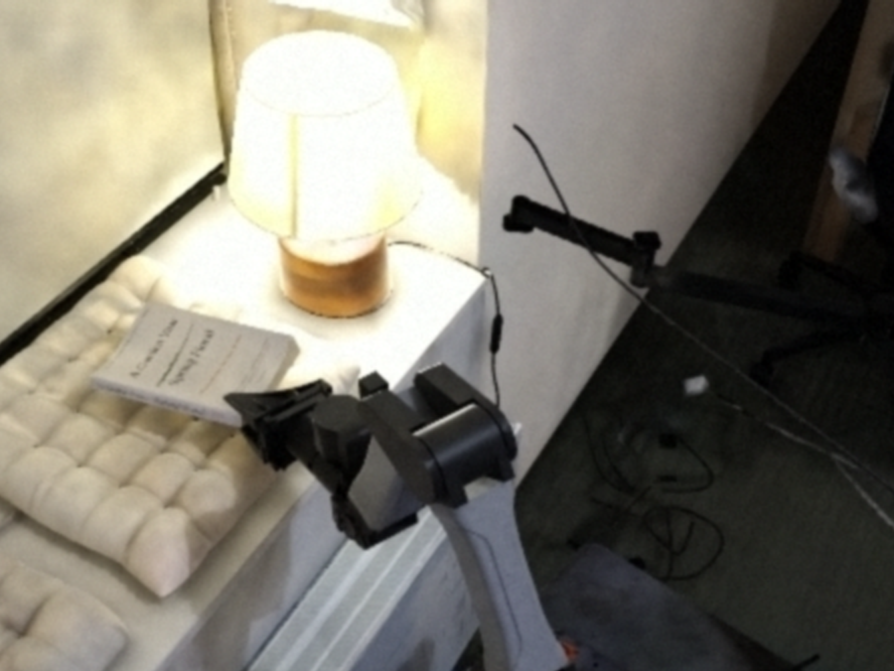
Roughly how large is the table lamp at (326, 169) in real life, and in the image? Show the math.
Actual size ≈ 38.6 cm
Endpoints: (310, 313), (343, 34)
Size in the image = √((343 - 310)² + (313 - 34)²) = 281 px
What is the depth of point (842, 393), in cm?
266.6
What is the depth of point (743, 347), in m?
2.77
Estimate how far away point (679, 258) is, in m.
3.00
